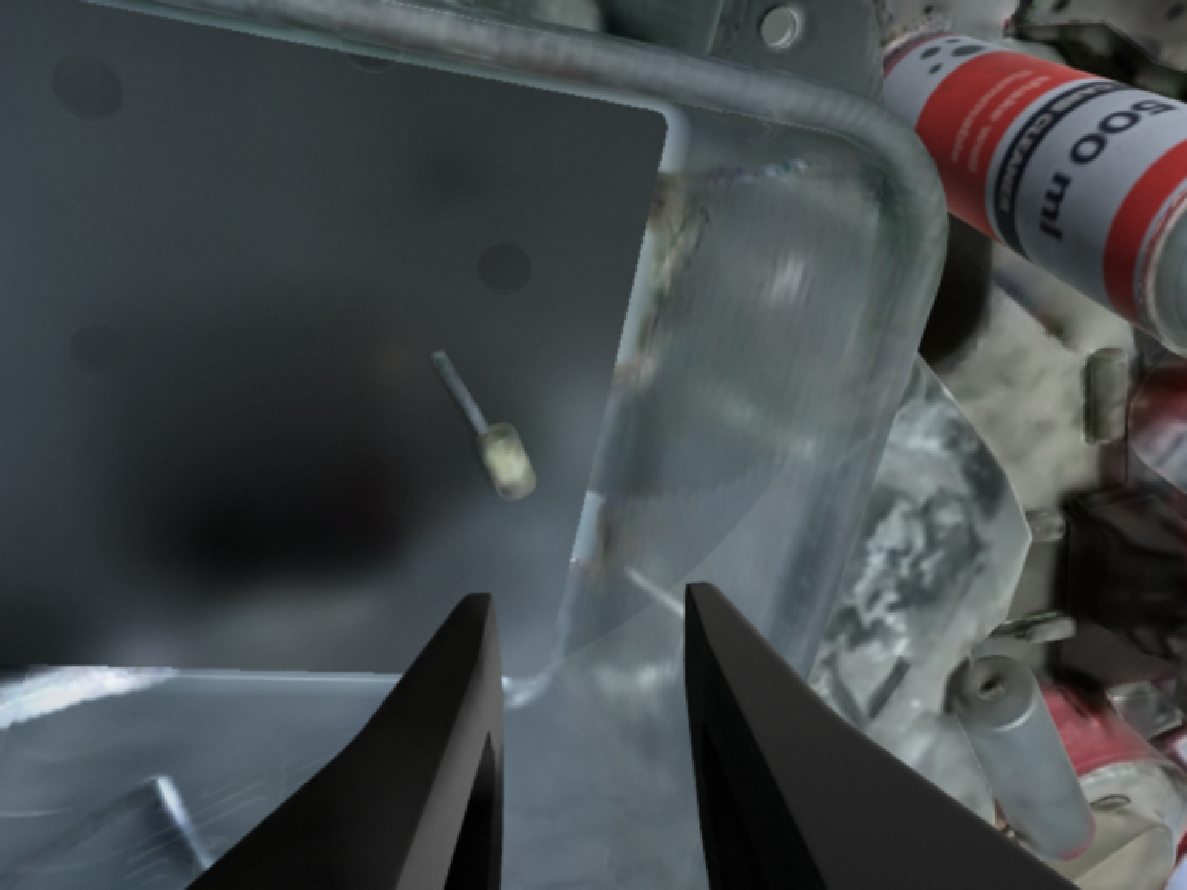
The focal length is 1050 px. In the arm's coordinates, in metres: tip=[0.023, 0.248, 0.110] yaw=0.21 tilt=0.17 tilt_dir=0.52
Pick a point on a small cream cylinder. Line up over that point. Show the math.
Small cream cylinder: at (501, 461)
Where the gripper would land: (497, 323)
Offset right in the picture ≈ -0.003 m
Offset up in the picture ≈ -0.023 m
Picture right, in the arm's axes = (cos(yaw), sin(yaw)) = (cos(0.21), sin(0.21)) = (0.978, 0.208)
Picture up, in the arm's axes = (-sin(yaw), cos(yaw)) = (-0.208, 0.978)
Move = offset right × picture right + offset up × picture up = -0.003 × (0.978, 0.208) + (-0.023) × (-0.208, 0.978) = (0.002, -0.023) m
New position = tip + move = (0.023, 0.248) + (0.002, -0.023) = (0.025, 0.225) m
Length of the move = √(0.002² + (-0.023)²) = 0.023 m
Lined up to begin with (within 0.02 m)? 0.023 ≥ 0.02, so no
